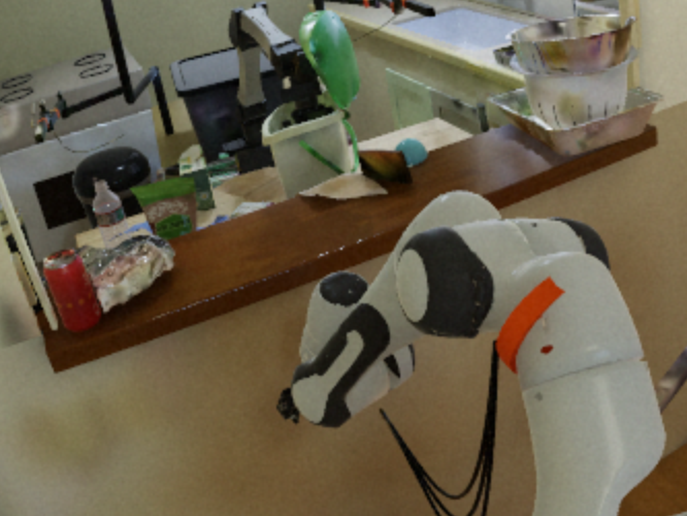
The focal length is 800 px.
- real distance the bin near (302,174) to the spot at (630,512): 4.1 feet
- real distance the spot at (642,133) to the spot at (79,314): 3.7 feet
- real distance the spot at (454,320) to the spot at (112,459): 3.0 feet
- real distance the spot at (667,271) to the spot at (500,438): 1.8 feet
- sensor-to-bin near (302,174) distance: 5.9 feet
- distance camera to the spot at (454,320): 2.3 feet
- range to the spot at (79,314): 4.0 feet
